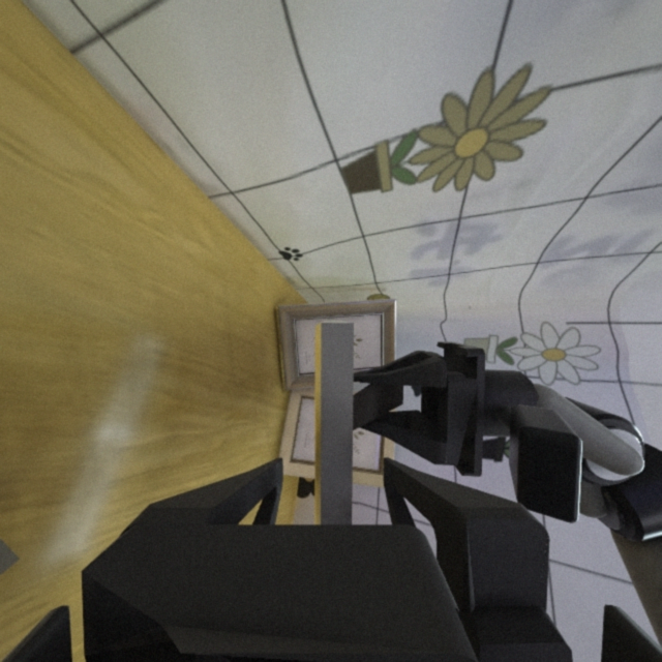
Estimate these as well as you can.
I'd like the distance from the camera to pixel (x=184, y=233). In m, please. 0.234 m
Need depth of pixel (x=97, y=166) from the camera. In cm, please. 17.0 cm
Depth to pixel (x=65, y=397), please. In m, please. 0.157 m
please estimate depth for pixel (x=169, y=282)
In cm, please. 22.1 cm
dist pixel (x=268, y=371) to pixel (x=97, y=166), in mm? 278 mm
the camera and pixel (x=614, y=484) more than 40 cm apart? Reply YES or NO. NO
